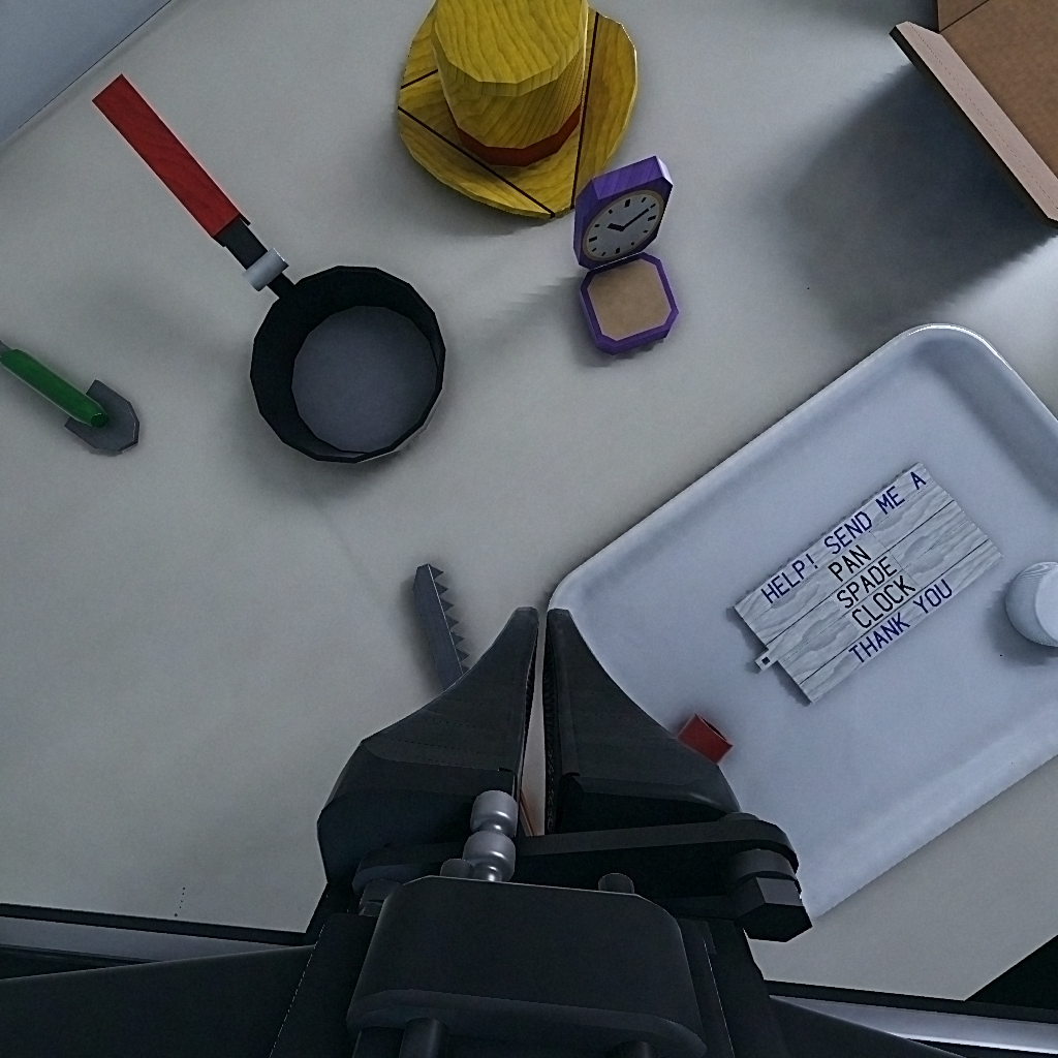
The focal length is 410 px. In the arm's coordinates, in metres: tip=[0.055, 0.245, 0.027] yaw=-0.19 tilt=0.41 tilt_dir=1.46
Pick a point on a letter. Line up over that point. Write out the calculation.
Letter: pixel (811, 607)
Spot straight below the gripper: (548, 596)
Gap right in the image: about 0.130 m
Gap up in the image: about 0.006 m (measured parallel to the ground, though from here the point appears below the landing spot)
Image right, in the arm's axes = (cos(yaw), sin(yaw)) = (cos(-0.19), sin(-0.19)) = (0.982, -0.189)
Image up, in the arm's axes = (-sin(yaw), cos(yaw)) = (0.189, 0.982)
Move = gap right * image right + gap up * image up = 0.130 * (0.982, -0.189) + 0.006 * (0.189, 0.982) = (0.129, -0.019) m
Goal = tip + move = (0.055, 0.245) + (0.129, -0.019) = (0.184, 0.226) m
Distance to move = sqrt(0.129^2 + (-0.019)^2) = 0.130 m
Lined up before moving (within 0.02 m)? 0.130 >= 0.02, so no
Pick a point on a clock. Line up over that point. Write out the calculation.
Clock: pixel (609, 203)
Spot straight below the gripper: (548, 596)
Gap right in the image: about 0.015 m
Gap up in the image: about 0.176 m
Image right, in the arm's axes = (cos(yaw), sin(yaw)) = (cos(-0.19), sin(-0.19)) = (0.982, -0.189)
Image up, in the arm's axes = (-sin(yaw), cos(yaw)) = (0.189, 0.982)
Move = gap right * image right + gap up * image up = 0.015 * (0.982, -0.189) + 0.176 * (0.189, 0.982) = (0.048, 0.170) m
Goal = tip + move = (0.055, 0.245) + (0.048, 0.170) = (0.103, 0.415) m
Distance to move = sqrt(0.048^2 + 0.170^2) = 0.177 m
Lined up before moving (within 0.02 m)? 0.177 >= 0.02, so no
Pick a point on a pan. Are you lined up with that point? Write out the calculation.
Pan: pixel (340, 351)
Spot straight below the gripper: (548, 596)
Gap right in the image: about -0.125 m
Gap up in the image: about 0.128 m
Image right, in the arm's axes = (cos(yaw), sin(yaw)) = (cos(-0.19), sin(-0.19)) = (0.982, -0.189)
Image up, in the arm's axes = (-sin(yaw), cos(yaw)) = (0.189, 0.982)
Move = gap right * image right + gap up * image up = -0.125 * (0.982, -0.189) + 0.128 * (0.189, 0.982) = (-0.099, 0.149) m
Goal = tip + move = (0.055, 0.245) + (-0.099, 0.149) = (-0.044, 0.394) m
Distance to move = sqrt((-0.099)^2 + 0.149^2) = 0.179 m
Lined up (within 0.02 m)? 0.179 >= 0.02, so no
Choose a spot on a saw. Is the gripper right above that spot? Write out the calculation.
Saw: pixel (442, 639)
Spot straight below the gripper: (548, 596)
Gap right in the image: about -0.053 m
Gap up in the image: about -0.025 m
Image right, in the arm's axes = (cos(yaw), sin(yaw)) = (cos(-0.19), sin(-0.19)) = (0.982, -0.189)
Image up, in the arm's axes = (-sin(yaw), cos(yaw)) = (0.189, 0.982)
Move = gap right * image right + gap up * image up = -0.053 * (0.982, -0.189) + (-0.025) * (0.189, 0.982) = (-0.057, -0.015) m
Goal = tip + move = (0.055, 0.245) + (-0.057, -0.015) = (-0.002, 0.230) m
Distance to move = sqrt((-0.057)^2 + (-0.015)^2) = 0.059 m
Lined up (within 0.02 m)? 0.059 >= 0.02, so no
